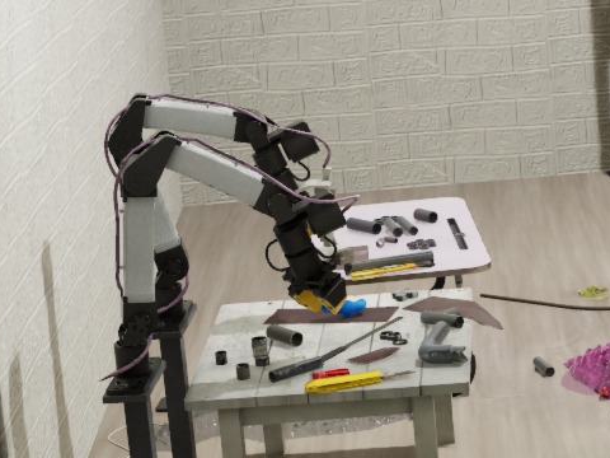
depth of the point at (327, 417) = 4.0 meters
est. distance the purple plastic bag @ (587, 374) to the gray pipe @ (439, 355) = 0.9 meters
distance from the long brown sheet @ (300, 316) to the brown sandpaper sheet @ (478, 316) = 0.4 meters
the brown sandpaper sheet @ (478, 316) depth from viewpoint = 4.4 meters
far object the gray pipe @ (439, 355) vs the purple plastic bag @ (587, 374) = the purple plastic bag
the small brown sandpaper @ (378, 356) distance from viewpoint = 4.1 meters
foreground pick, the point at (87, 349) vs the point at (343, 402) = the point at (343, 402)
